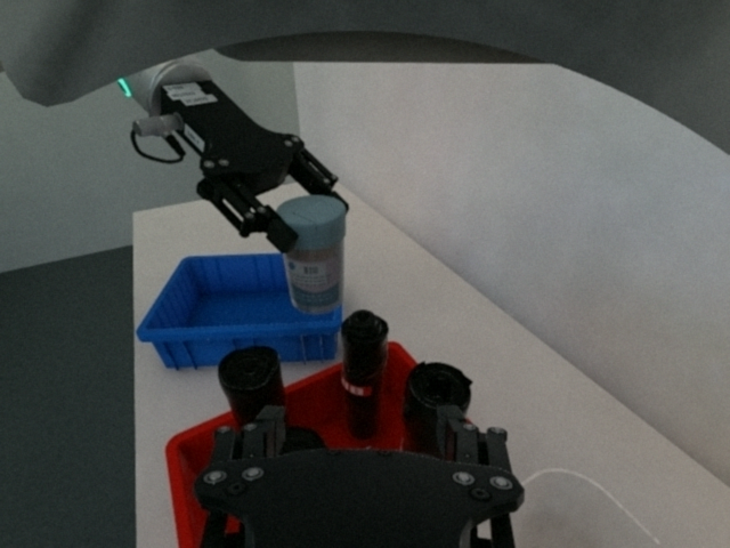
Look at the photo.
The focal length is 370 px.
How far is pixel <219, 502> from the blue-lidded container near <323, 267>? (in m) Straight-line distance, pixel <219, 502> to the blue-lidded container near <323, 267>: 0.180 metres.
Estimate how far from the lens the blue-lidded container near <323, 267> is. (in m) The camera sees the blue-lidded container near <323, 267> at a depth of 0.262 metres.
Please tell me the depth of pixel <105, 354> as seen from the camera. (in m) In this image, the depth of pixel <105, 354> is roughly 1.493 metres.
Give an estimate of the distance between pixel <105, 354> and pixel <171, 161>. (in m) The distance from pixel <105, 354> to pixel <171, 161> is 1.542 metres.
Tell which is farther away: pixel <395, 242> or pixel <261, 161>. Comparing pixel <261, 161> and pixel <395, 242>, the more distant object is pixel <395, 242>.
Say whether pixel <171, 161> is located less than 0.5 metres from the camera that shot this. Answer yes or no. yes
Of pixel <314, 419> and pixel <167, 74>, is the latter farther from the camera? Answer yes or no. no
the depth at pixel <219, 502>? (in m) As far as I can tell, pixel <219, 502> is 0.093 metres from the camera.
